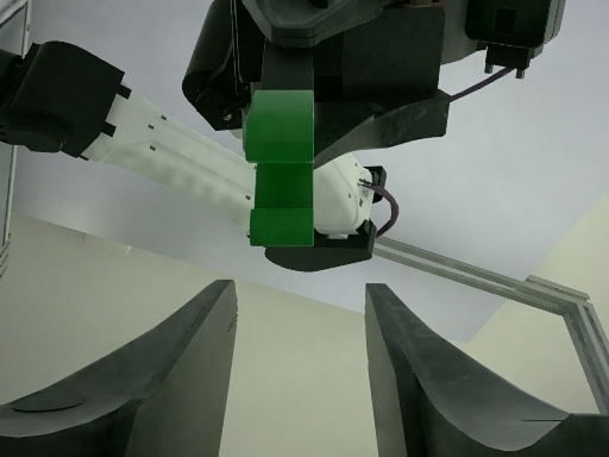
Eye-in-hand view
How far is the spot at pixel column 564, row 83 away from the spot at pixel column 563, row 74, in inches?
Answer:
0.6
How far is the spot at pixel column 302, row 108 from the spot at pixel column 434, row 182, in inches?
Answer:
32.3
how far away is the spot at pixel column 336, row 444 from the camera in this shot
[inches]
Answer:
64.3
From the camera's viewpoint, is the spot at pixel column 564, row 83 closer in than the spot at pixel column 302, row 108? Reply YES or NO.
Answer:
NO.
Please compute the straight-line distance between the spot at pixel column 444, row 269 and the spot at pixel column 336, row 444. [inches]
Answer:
30.5
